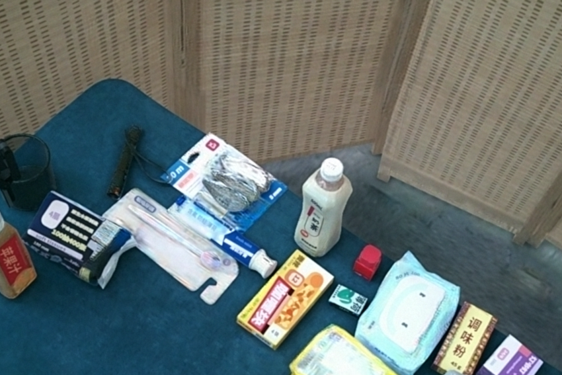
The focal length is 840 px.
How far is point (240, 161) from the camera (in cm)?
140.3
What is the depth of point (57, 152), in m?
1.405
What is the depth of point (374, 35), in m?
1.894
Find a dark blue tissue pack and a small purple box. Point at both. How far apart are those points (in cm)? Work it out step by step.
Dark blue tissue pack: at (67, 234), depth: about 128.3 cm
Small purple box: at (505, 364), depth: about 124.5 cm
Difference across the image: about 68.9 cm
Depth difference = 128.3 - 124.5 = 3.8 cm
Straight-line distance = sqrt(difference across the image^2 + depth difference^2) = sqrt(68.9^2 + 3.8^2) = 69.0 cm
